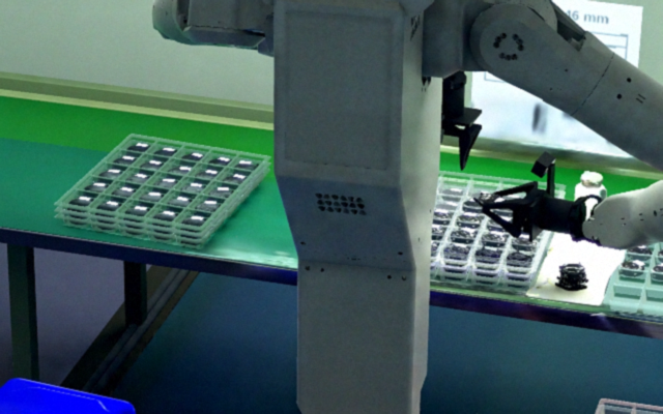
**Based on this photo, what's the distance between the surface at <152, 286> and the surface at <252, 241>?**
~138 cm

**Based on this photo, what's the distance between the surface at <290, 202> and the stack tray at pixel <164, 236>?**
~76 cm

**Based on this photo, what's the distance between the surface at <229, 72> and the surface at <41, 299>?**
~104 cm

**Based on this photo, what's the distance between the surface at <261, 235> and the surface at <58, 325>?**
~127 cm

**How much greater is the camera distance to the surface at <41, 299> than to the stack tray at pixel <164, 236>?**
The surface at <41, 299> is 132 cm farther back.

